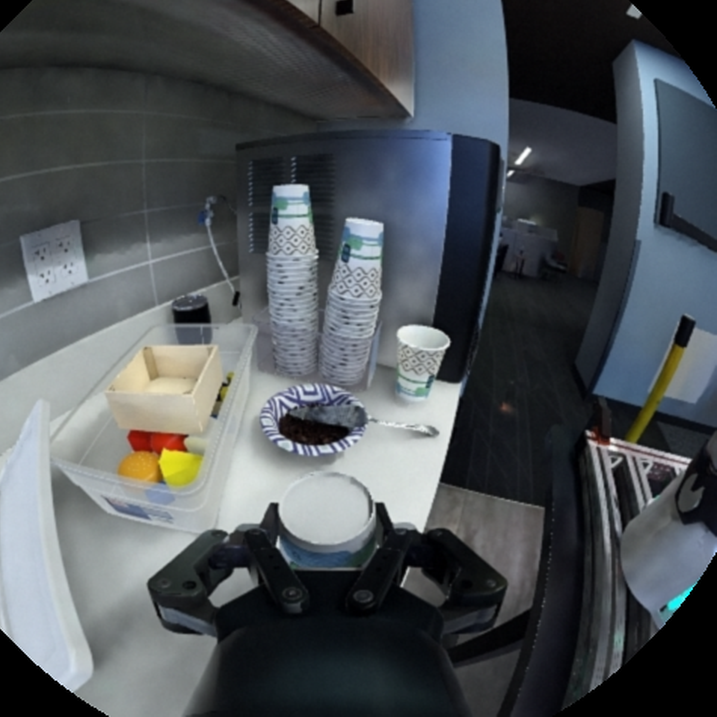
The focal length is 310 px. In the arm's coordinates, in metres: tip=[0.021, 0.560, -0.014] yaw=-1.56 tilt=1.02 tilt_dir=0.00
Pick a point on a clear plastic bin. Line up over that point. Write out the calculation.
Clear plastic bin: at (89, 438)
Spot straight below the gripper: (327, 527)
Offset right in the image ≈ -0.291 m
Offset up in the image ≈ 0.085 m
Image right, in the arm's axes = (cos(yaw), sin(yaw)) = (cos(-1.56), sin(-1.56)) = (0.011, -1.000)
Image up, in the arm's axes = (-sin(yaw), cos(yaw)) = (1.000, 0.011)
Move = offset right × image right + offset up × image up = -0.291 × (0.011, -1.000) + 0.085 × (1.000, 0.011) = (0.082, 0.292) m
New position = tip + move = (0.021, 0.560) + (0.082, 0.292) = (0.103, 0.852) m
Length of the move = √(0.082² + 0.292²) = 0.303 m
Lined up already (within 0.02 m)? 0.303 ≥ 0.02, so no
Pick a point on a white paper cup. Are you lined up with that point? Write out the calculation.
White paper cup: at (430, 350)
Spot straight below the gripper: (327, 527)
Offset right in the image ≈ 0.150 m
Offset up in the image ≈ 0.272 m
Image right, in the arm's axes = (cos(yaw), sin(yaw)) = (cos(-1.56), sin(-1.56)) = (0.011, -1.000)
Image up, in the arm's axes = (-sin(yaw), cos(yaw)) = (1.000, 0.011)
Move = offset right × image right + offset up × image up = 0.150 × (0.011, -1.000) + 0.272 × (1.000, 0.011) = (0.274, -0.147) m
New position = tip + move = (0.021, 0.560) + (0.274, -0.147) = (0.295, 0.413) m
Length of the move = √(0.274² + (-0.147)²) = 0.311 m
Lined up (within 0.02 m)? 0.311 ≥ 0.02, so no
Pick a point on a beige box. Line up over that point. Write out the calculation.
Beige box: at (148, 400)
Spot straight below the gripper: (327, 527)
Offset right in the image ≈ -0.217 m
Offset up in the image ≈ 0.142 m
Image right, in the arm's axes = (cos(yaw), sin(yaw)) = (cos(-1.56), sin(-1.56)) = (0.011, -1.000)
Image up, in the arm's axes = (-sin(yaw), cos(yaw)) = (1.000, 0.011)
Move = offset right × image right + offset up × image up = -0.217 × (0.011, -1.000) + 0.142 × (1.000, 0.011) = (0.140, 0.219) m
New position = tip + move = (0.021, 0.560) + (0.140, 0.219) = (0.161, 0.779) m
Length of the move = √(0.140² + 0.219²) = 0.260 m
Lined up already (within 0.02 m)? 0.260 ≥ 0.02, so no
